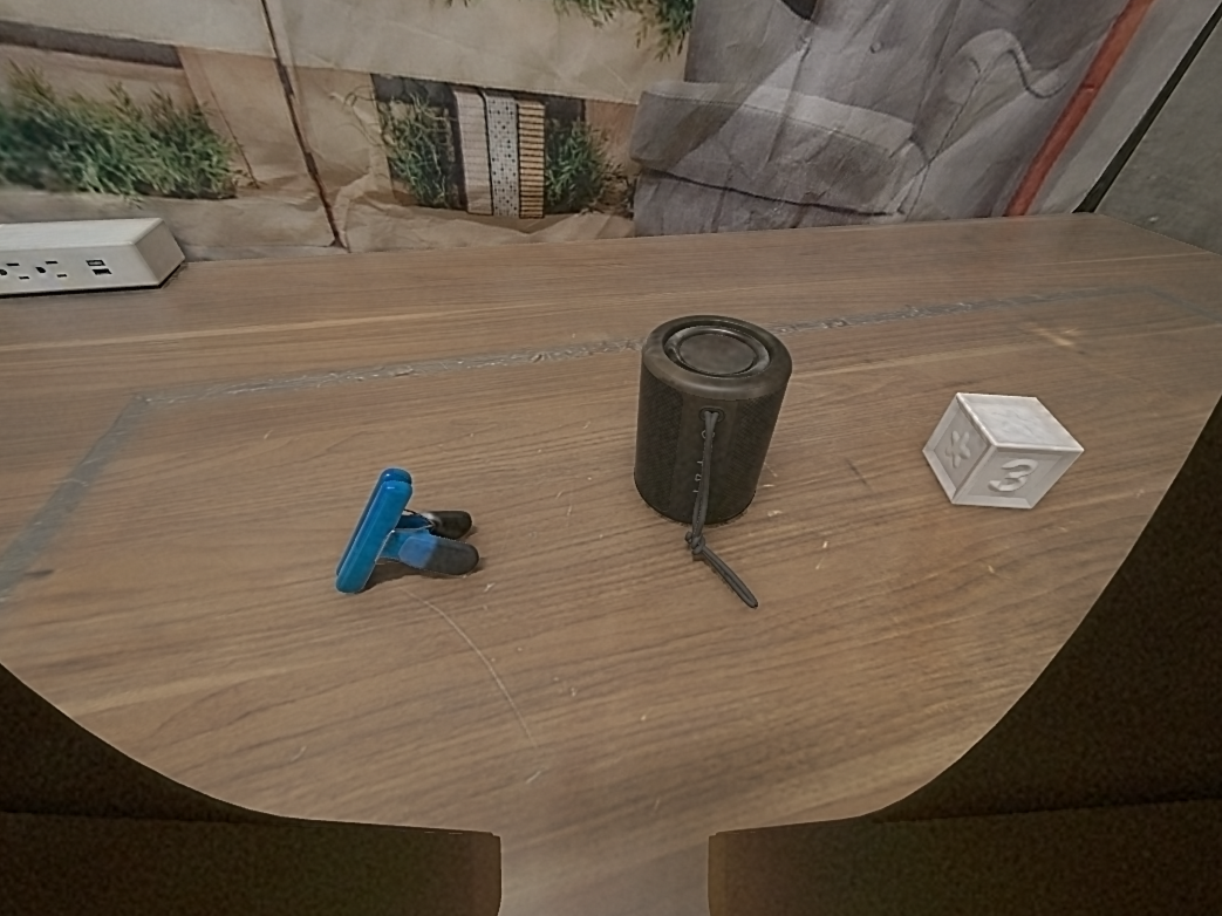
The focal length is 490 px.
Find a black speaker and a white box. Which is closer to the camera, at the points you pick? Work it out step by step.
Black speaker: at (704, 479), depth: about 25.4 cm
White box: at (974, 446), depth: about 30.5 cm
Compare the depths: 25.4 < 30.5
Closer to the camera: black speaker
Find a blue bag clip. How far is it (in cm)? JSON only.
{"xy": [439, 531], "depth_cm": 27.0}
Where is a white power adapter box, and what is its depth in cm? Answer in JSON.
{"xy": [132, 244], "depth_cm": 47.1}
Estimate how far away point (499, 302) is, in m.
0.507
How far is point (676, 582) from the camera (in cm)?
27.0
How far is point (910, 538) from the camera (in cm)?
29.9
